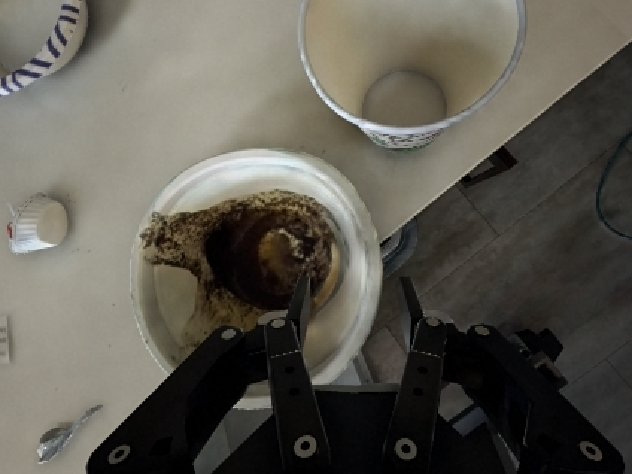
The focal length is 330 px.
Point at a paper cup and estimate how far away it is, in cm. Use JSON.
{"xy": [427, 35], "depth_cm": 19.5}
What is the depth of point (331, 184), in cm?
19.2
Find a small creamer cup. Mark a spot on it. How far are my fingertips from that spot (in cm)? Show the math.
Where the fingertips would meet: pixel (355, 290), depth ≈ 18.6 cm
Small creamer cup: pixel (49, 221), depth ≈ 26.1 cm
Ahead = object depth - fingertip depth = 26.1 - 18.6 = 7.5 cm
Right of the fingertips ≈ -24.0 cm
Down from the fingertips ≈ -3.2 cm
Total distance = √(ahead² + right² + down²) = √(7.5² + (-24.0)² + (-3.2)²) = 25.3 cm
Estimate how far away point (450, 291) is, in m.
1.056
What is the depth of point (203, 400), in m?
0.113
